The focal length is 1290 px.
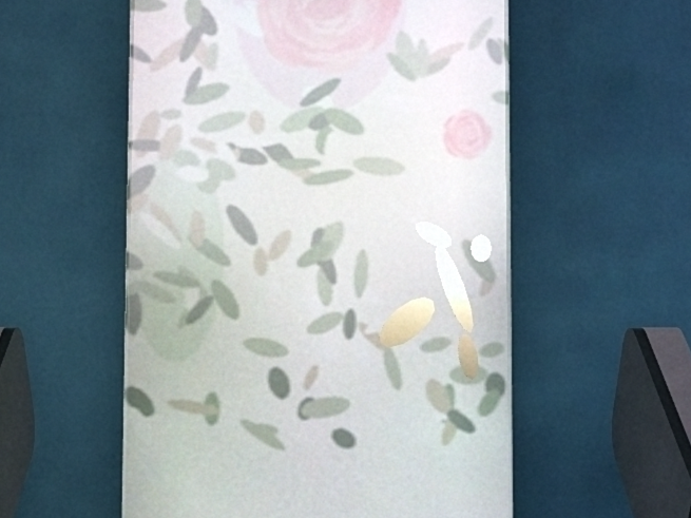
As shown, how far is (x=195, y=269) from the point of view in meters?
0.189

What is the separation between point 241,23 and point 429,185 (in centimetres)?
3.7

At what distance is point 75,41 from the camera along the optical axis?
0.238m

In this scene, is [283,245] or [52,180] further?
[52,180]

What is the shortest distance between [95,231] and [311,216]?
6.0 cm

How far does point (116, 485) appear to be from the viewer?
0.230 meters

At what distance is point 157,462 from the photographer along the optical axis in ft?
0.611

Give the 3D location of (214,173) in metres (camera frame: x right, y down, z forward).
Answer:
(-0.019, -0.013, 0.191)

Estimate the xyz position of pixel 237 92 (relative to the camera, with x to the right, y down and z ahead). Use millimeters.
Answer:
(-16, -25, 192)

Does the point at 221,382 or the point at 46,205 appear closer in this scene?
the point at 221,382

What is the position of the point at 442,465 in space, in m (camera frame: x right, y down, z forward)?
(0.014, 0.030, 0.187)

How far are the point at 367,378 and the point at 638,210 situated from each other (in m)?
0.076

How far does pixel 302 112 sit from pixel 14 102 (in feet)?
0.231

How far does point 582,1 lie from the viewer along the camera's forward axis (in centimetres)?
24.2

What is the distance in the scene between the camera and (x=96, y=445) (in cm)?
23.0

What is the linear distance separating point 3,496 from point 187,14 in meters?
0.075

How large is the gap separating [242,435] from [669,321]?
0.090m

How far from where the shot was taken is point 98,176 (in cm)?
23.5

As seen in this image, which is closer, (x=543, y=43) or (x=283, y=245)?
(x=283, y=245)

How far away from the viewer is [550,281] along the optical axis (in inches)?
9.29

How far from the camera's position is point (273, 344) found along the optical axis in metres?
0.189
